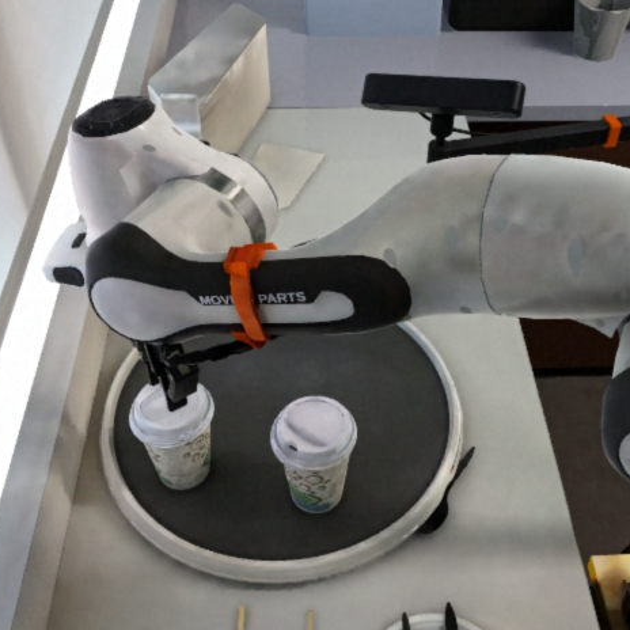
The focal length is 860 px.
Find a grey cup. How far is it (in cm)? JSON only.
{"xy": [599, 41], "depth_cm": 175.3}
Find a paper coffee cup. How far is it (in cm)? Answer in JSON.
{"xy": [317, 494], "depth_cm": 95.5}
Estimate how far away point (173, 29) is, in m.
1.858
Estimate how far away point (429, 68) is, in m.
1.758
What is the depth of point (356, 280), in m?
0.558
